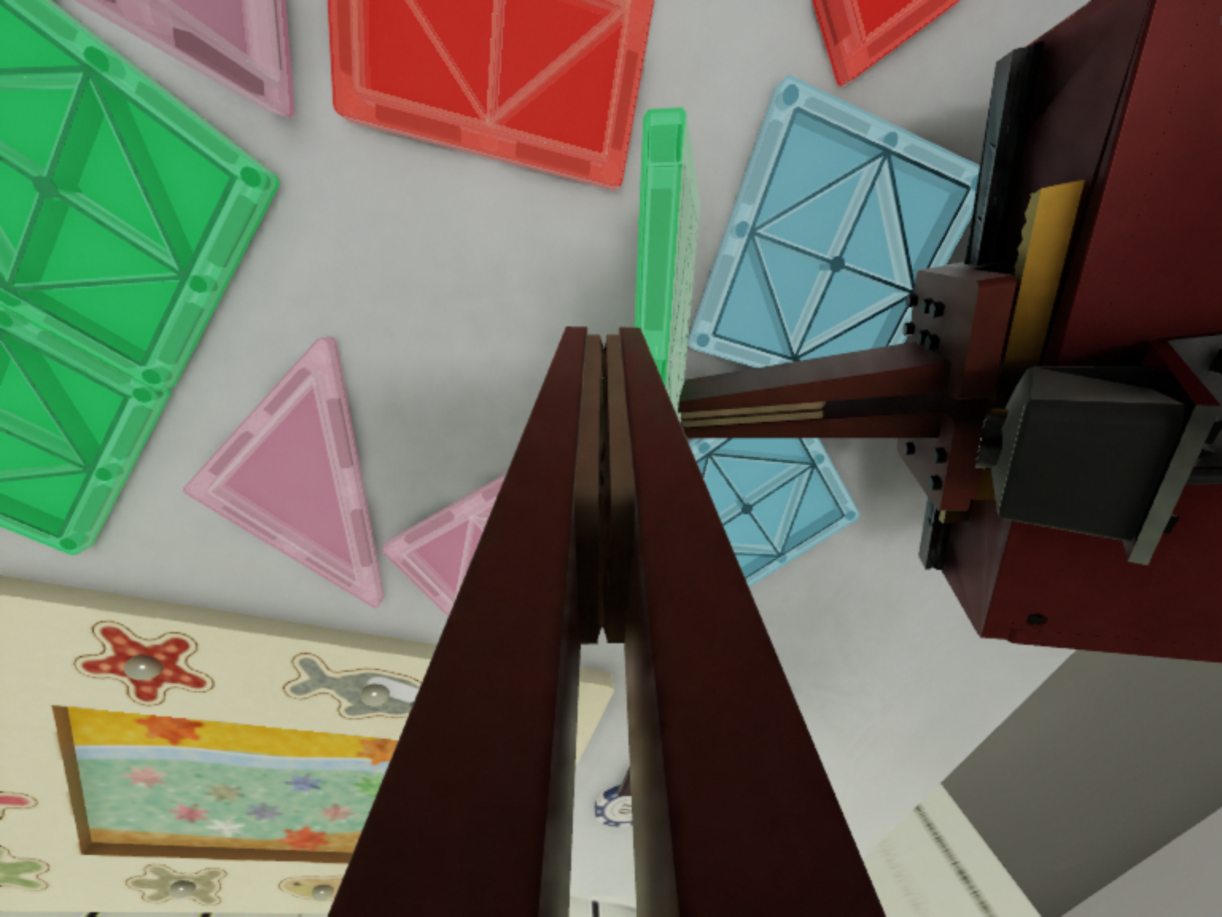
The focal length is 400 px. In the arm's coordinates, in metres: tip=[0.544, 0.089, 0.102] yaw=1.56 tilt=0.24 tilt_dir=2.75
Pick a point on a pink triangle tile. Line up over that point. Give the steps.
Pink triangle tile: at (288, 492)
Going straight down, the gripper lands at: (582, 340)
Gap right in the picture ≈ -0.102 m
Gap up in the picture ≈ -0.050 m
Picture right, in the arm's axes = (cos(yaw), sin(yaw)) = (cos(1.56), sin(1.56)) = (0.011, 1.000)
Picture up, in the arm's axes = (-sin(yaw), cos(yaw)) = (-1.000, 0.011)
Move = gap right × picture right + gap up × picture up = -0.102 × (0.011, 1.000) + (-0.050) × (-1.000, 0.011) = (0.049, -0.103) m
Goal = tip + move = (0.544, 0.089) + (0.049, -0.103) = (0.593, -0.014) m
Distance to move = √(0.049² + (-0.103)²) = 0.114 m
Lined up to begin with (within 0.02 m)? 0.114 ≥ 0.02, so no
